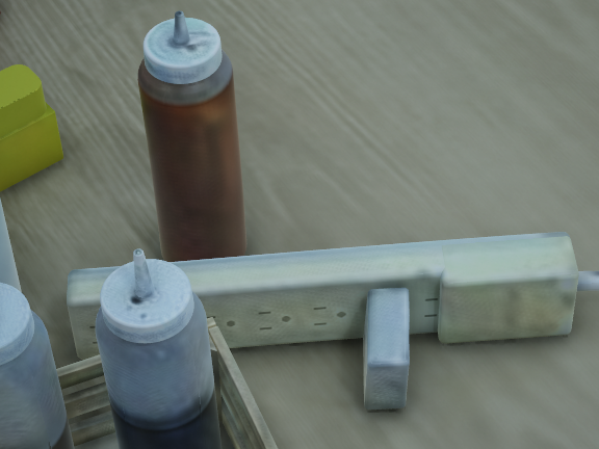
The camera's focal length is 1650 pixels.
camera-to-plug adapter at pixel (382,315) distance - 83.4 centimeters.
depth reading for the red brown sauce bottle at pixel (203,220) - 87.5 centimeters.
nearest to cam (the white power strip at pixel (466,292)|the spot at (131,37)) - The white power strip at pixel (466,292).
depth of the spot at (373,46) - 104.2 centimeters.
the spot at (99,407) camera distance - 82.1 centimeters.
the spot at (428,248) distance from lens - 85.4 centimeters.
